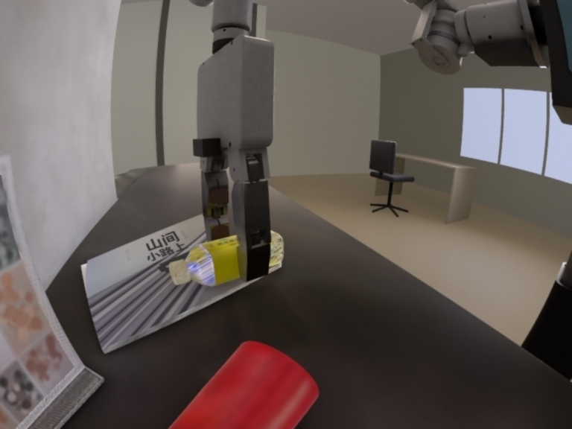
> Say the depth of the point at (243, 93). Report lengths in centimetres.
23
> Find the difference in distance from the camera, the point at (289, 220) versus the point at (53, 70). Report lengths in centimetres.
35
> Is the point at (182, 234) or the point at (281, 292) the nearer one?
point at (281, 292)
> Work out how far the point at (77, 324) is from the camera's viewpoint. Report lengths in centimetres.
23
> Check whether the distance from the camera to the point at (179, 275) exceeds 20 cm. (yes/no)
Yes
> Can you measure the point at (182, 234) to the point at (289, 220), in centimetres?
27
